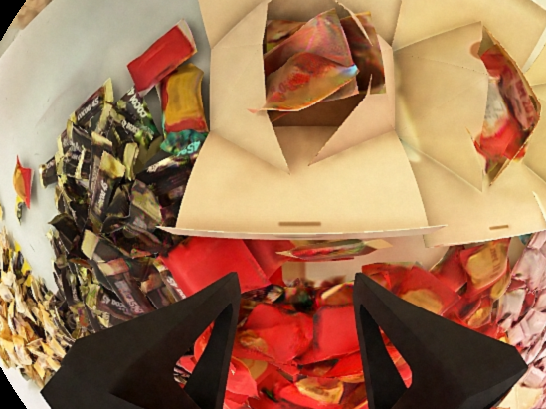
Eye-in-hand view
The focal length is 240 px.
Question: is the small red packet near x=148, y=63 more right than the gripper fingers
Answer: no

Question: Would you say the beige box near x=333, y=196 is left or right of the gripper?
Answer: right

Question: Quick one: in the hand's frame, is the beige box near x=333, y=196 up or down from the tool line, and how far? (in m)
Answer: up 0.032 m

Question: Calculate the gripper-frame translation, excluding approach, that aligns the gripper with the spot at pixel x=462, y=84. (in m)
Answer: right 0.098 m, then up 0.099 m

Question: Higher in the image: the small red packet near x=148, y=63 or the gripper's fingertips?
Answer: the small red packet near x=148, y=63

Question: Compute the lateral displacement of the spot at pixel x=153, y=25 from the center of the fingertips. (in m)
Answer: left 0.120 m

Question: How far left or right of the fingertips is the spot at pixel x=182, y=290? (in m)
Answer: left 0.082 m

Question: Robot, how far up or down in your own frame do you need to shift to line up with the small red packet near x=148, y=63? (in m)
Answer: up 0.122 m

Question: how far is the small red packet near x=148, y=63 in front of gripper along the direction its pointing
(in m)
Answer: approx. 0.076 m

